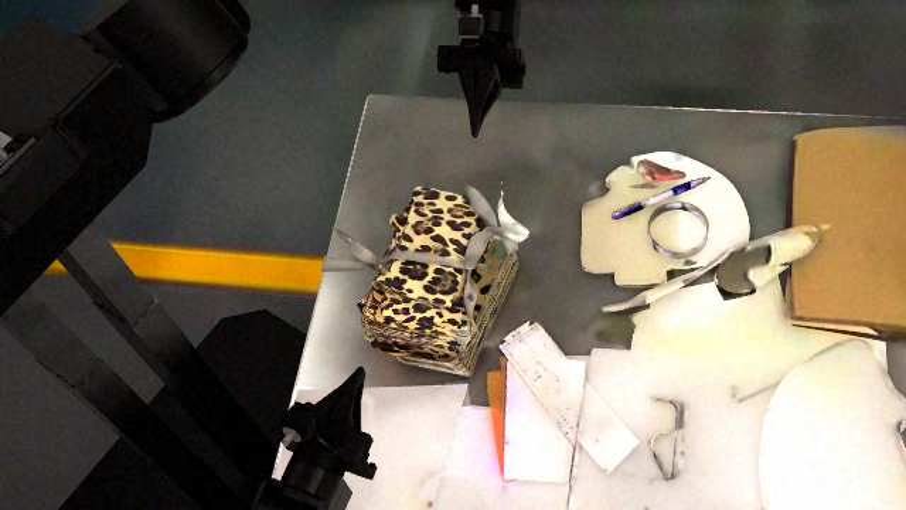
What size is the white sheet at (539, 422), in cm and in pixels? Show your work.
Actual size ≈ 16.4 cm
Edge pixels: (536, 481), (544, 358)
Size in the image = sqrt((544 - 536)^2 + (481 - 358)^2) = 123 px
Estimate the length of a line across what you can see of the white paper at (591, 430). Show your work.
Actual size ≈ 5.6 cm
Edge pixels: (579, 441), (611, 412)
Size in the image = sqrt((611 - 579)^2 + (441 - 412)^2) = 43 px
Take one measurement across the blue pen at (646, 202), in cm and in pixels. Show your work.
Actual size ≈ 15.2 cm
Edge pixels: (611, 217), (710, 177)
Size in the image = sqrt((710 - 611)^2 + (217 - 177)^2) = 107 px
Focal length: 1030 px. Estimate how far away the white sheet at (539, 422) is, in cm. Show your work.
Distance = focal length * actual size / size in the image = 1030 * 16.4 / 123 = 137.3 cm
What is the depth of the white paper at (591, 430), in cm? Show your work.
Distance = focal length * actual size / size in the image = 1030 * 5.6 / 43 = 134.1 cm
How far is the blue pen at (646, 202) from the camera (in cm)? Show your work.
Distance = focal length * actual size / size in the image = 1030 * 15.2 / 107 = 146.3 cm
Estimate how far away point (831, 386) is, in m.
1.248
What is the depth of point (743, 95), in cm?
243.5
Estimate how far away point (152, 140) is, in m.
2.590
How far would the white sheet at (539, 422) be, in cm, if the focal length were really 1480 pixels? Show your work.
Distance = focal length * actual size / size in the image = 1480 * 16.4 / 123 = 197.3 cm
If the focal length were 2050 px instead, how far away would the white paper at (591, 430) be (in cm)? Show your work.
Distance = focal length * actual size / size in the image = 2050 * 5.6 / 43 = 267.0 cm
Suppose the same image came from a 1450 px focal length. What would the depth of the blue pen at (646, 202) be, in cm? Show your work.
Distance = focal length * actual size / size in the image = 1450 * 15.2 / 107 = 206.0 cm
